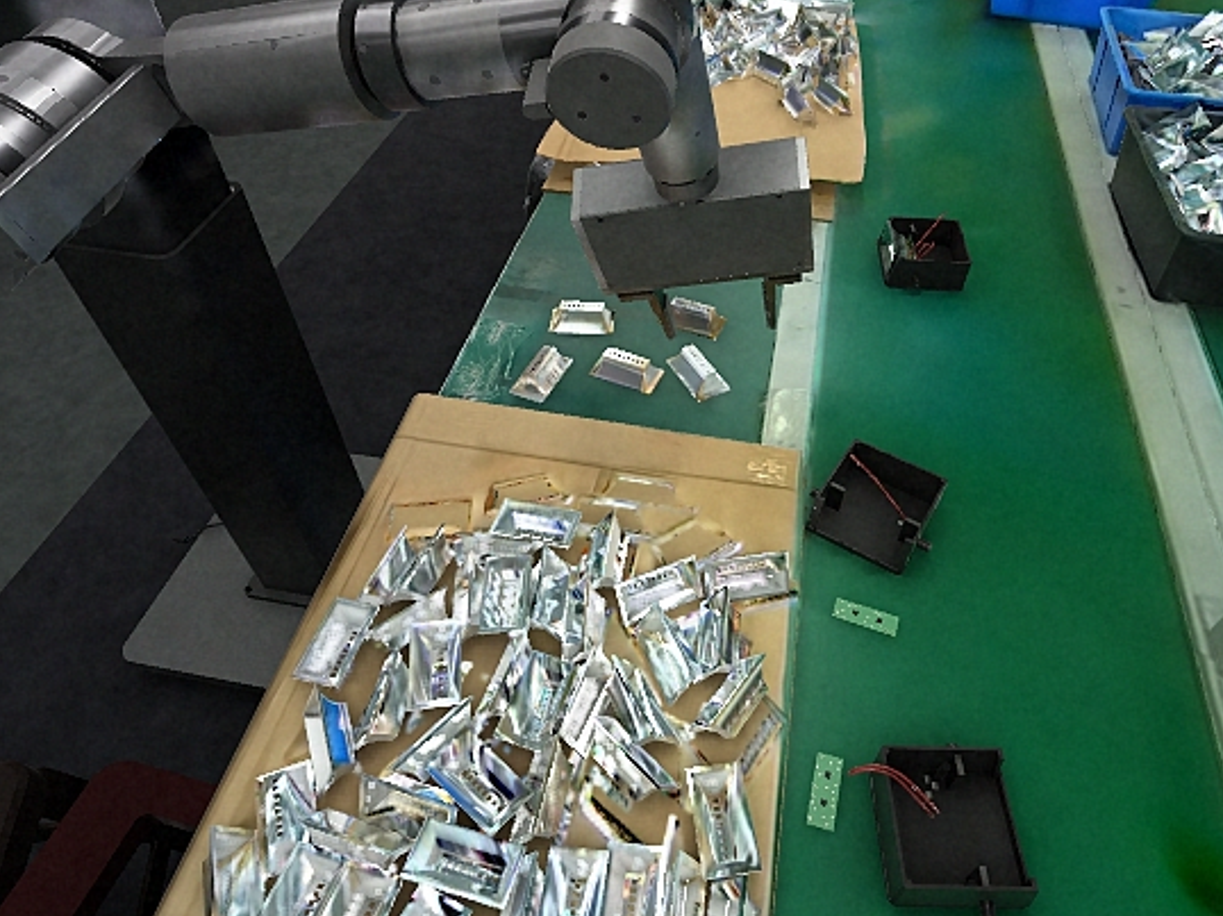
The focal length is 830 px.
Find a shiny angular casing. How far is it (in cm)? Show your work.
Location: (662, 642)
Edges: (647, 611), (685, 688)
Size in pixels = sqrt((685 - 647)^2 + (688 - 611)^2) = 86 px
Physical size: about 6.2 cm
Depth = focal length * physical size / size in pixels = 830 * 6.2 / 86 = 59.8 cm
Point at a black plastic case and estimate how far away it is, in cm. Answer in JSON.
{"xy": [964, 817], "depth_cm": 52.0}
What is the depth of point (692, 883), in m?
0.485
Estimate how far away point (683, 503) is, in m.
0.678
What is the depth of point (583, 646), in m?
0.557
